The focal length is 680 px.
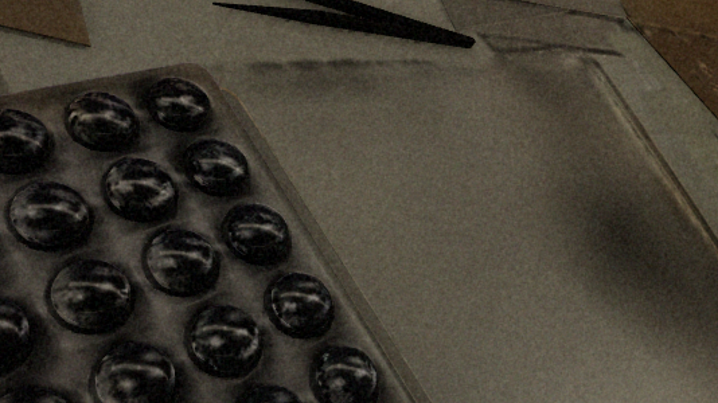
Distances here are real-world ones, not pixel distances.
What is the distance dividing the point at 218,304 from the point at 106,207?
0.109ft

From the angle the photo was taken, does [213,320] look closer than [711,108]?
Yes

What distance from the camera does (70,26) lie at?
0.262 metres

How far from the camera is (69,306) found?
0.135 m

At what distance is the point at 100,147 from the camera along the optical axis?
0.546 ft

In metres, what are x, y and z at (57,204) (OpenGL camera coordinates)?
(-0.064, -0.001, -0.144)

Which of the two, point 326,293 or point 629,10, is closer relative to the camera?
point 326,293

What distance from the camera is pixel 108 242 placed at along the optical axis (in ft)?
0.488

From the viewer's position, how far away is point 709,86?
0.450 meters

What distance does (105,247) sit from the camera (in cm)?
14.8

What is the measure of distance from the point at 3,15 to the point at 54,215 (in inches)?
5.77

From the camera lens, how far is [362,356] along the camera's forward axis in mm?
154

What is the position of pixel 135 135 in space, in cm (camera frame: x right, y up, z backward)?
(-5.5, 1.6, -16.9)

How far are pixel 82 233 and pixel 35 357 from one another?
31 mm

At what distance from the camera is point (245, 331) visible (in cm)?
14.6

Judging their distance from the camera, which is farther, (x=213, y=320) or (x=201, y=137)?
(x=201, y=137)
